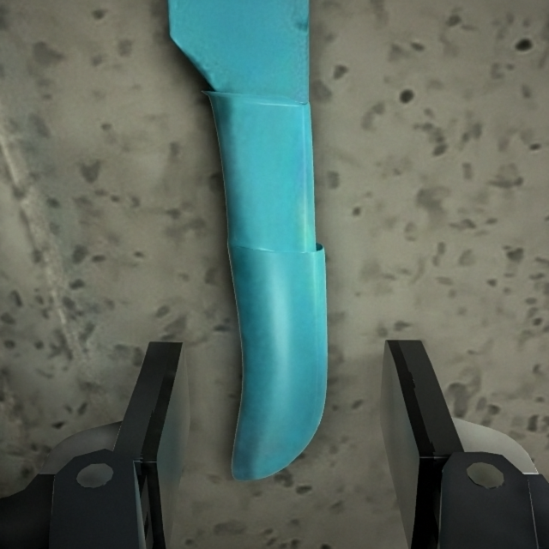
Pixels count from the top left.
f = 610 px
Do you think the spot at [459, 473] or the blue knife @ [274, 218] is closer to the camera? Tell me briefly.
The spot at [459, 473], by the look of it.
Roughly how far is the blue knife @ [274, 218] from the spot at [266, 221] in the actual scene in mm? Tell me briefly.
approx 2 millimeters
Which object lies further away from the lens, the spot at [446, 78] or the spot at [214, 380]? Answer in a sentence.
The spot at [214, 380] is farther.
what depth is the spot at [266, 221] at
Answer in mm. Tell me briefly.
Maybe 134 millimeters.
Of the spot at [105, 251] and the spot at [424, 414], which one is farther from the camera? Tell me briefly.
Farther: the spot at [105, 251]
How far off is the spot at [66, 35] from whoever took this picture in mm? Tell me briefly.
136 millimeters, roughly.
